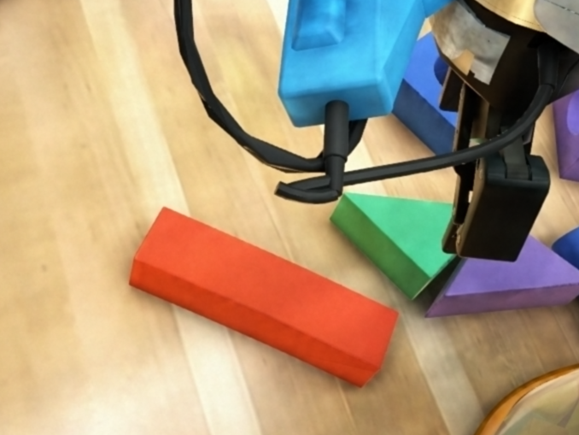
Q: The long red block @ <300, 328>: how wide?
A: About 5.1 centimeters.
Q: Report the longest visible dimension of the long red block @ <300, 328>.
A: About 14.9 centimeters.
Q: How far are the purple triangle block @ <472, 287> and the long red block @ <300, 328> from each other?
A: Estimated: 11.1 centimeters.
